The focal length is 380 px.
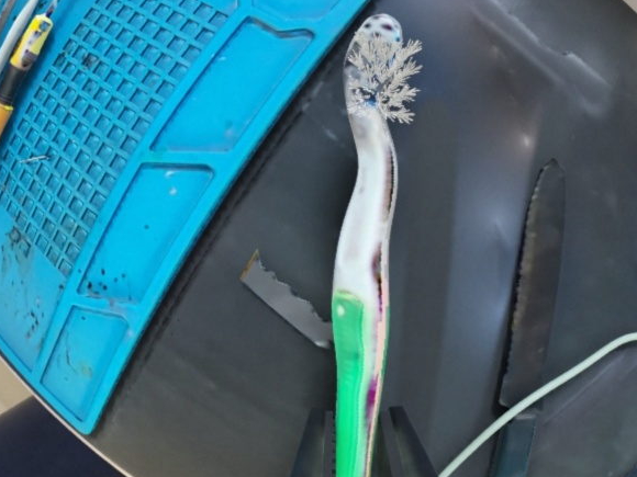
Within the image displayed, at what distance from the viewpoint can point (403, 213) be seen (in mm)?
127

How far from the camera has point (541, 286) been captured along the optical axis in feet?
0.399

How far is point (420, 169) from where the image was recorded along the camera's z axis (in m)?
0.125

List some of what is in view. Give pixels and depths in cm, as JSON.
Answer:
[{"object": "green white toothbrush", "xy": [367, 84], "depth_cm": 8.7}, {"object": "knife", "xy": [544, 203], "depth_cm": 12.1}]

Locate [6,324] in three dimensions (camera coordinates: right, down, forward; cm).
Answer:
(-14.8, 4.3, 13.8)

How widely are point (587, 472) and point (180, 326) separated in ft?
0.648

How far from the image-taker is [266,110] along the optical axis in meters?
0.121

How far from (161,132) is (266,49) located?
0.154 ft

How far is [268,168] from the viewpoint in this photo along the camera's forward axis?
128mm

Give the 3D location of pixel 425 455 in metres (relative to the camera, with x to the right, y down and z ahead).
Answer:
(0.024, 0.051, 0.077)

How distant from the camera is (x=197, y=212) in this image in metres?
0.125

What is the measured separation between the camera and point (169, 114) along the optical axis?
0.123 metres

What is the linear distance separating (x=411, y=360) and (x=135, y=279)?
4.10 inches

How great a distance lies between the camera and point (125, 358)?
5.17 inches

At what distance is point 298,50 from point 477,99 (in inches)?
2.58
